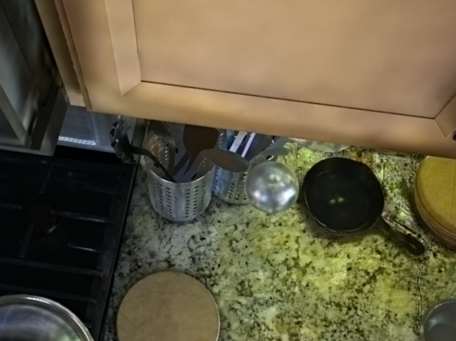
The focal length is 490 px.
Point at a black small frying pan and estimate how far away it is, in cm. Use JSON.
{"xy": [353, 188], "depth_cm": 98.1}
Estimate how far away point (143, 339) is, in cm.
84.0
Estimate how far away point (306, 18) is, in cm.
32.3
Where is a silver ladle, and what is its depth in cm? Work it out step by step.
Pixel: (275, 180)
Endpoints: (247, 177), (296, 197)
Span in the image = sqrt((296 - 247)^2 + (197 - 177)^2) = 53 px
Actual span ≈ 8.0 cm
Depth = focal length * actual span / span in the image = 490 * 8.0 / 53 = 74.0 cm
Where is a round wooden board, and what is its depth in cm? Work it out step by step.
Pixel: (179, 335)
Endpoints: (116, 324), (219, 324)
Span in the image = 219 - 116 = 103 px
Actual span ≈ 17.7 cm
Depth = focal length * actual span / span in the image = 490 * 17.7 / 103 = 84.2 cm
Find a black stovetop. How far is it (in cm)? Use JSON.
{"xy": [122, 201], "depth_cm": 93.3}
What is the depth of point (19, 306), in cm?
76.4
